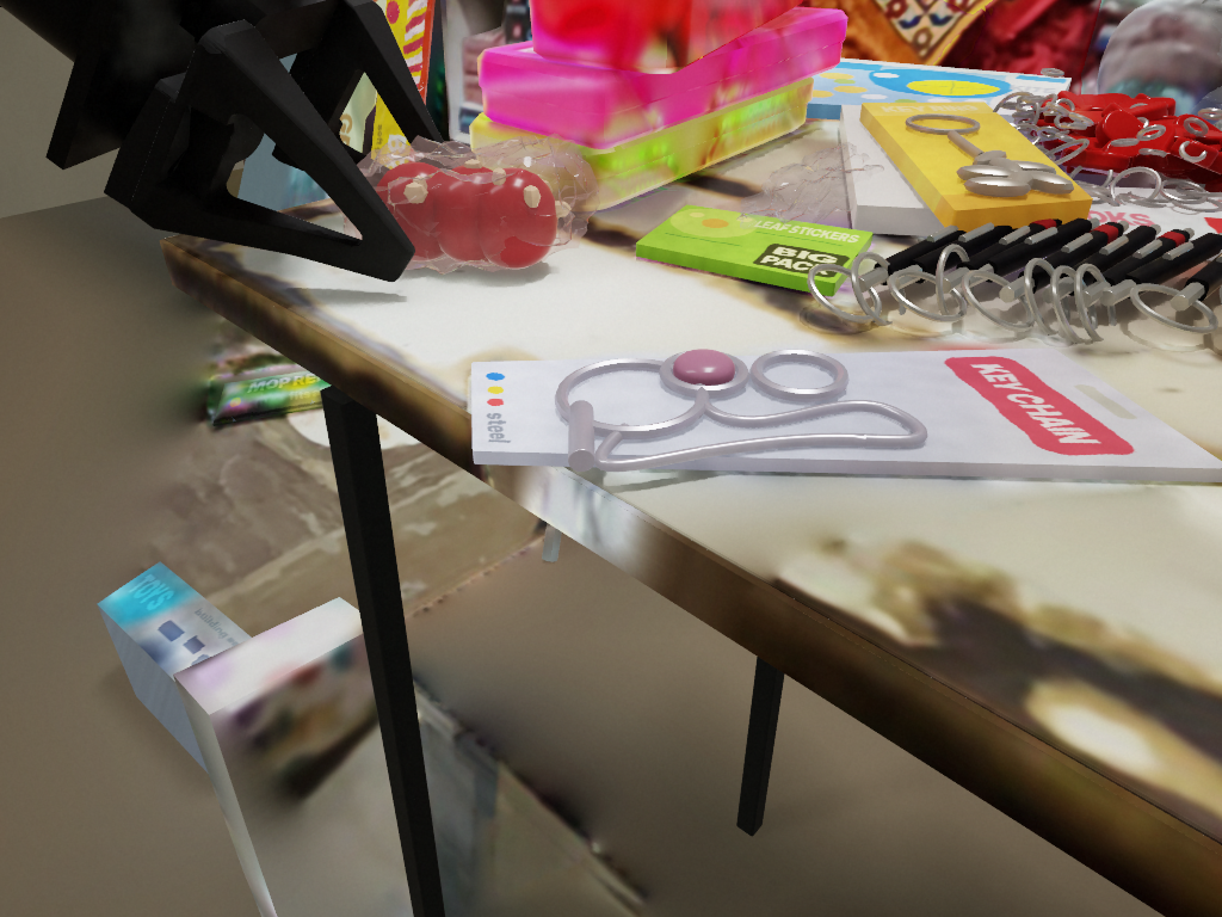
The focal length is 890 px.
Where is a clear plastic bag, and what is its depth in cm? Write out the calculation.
Position in the image: (535, 204)
Endpoints: (476, 148), (482, 269)
Apparent size = √((482 − 476)² + (269 − 148)²) = 121 px
True size ≈ 4.0 cm
Depth = focal length × true size ÷ apparent size = 890 × 4.0 ÷ 121 = 29.4 cm
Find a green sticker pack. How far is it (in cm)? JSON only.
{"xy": [707, 234], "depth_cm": 32.0}
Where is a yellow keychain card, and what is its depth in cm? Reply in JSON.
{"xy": [957, 173], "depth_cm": 32.2}
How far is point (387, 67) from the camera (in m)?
0.31
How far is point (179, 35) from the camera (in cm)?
27.3
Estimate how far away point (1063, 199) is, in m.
0.30
